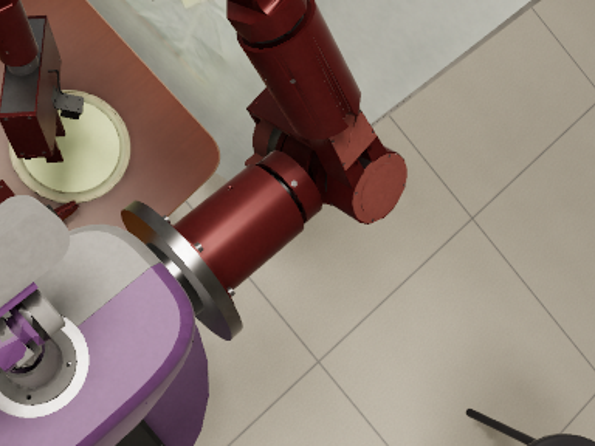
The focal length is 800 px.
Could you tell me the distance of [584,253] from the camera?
2321mm

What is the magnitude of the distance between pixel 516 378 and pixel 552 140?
702mm

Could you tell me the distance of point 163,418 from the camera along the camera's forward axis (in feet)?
5.329

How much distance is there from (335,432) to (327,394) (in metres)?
0.098

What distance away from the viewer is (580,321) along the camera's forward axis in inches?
89.74

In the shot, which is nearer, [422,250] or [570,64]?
[422,250]

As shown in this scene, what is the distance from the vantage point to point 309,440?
2.005 meters

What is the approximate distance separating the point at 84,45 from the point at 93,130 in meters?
0.141

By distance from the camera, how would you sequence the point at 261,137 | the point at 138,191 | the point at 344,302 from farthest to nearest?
the point at 344,302, the point at 138,191, the point at 261,137

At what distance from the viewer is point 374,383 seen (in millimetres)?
2078

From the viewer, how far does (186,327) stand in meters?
0.714

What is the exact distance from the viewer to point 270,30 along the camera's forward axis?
0.642m

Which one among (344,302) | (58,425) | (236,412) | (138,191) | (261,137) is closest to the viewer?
(58,425)

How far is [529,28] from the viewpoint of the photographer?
239.8 cm

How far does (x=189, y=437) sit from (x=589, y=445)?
847 mm

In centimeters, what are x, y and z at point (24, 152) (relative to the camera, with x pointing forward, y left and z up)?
(97.8, 33.6, 8.7)

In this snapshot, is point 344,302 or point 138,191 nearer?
point 138,191

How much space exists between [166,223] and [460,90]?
1691mm

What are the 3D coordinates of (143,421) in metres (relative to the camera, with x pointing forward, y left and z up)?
(1.609, 0.311, -0.402)

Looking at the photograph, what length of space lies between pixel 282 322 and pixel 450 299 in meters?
0.475

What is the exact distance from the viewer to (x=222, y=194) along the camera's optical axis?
831 mm

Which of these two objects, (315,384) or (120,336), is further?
(315,384)

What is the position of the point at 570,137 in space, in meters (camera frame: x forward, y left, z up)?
(2.375, -0.806, 0.253)
